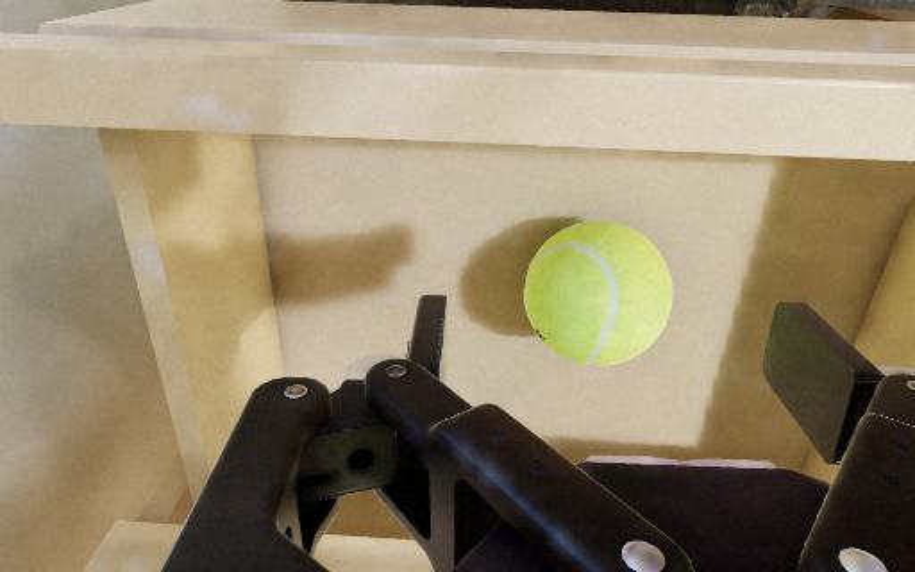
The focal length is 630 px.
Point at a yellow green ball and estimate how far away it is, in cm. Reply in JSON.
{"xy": [576, 290], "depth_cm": 26.2}
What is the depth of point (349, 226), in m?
0.32
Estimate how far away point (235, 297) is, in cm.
28.9
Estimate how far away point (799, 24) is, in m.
0.26
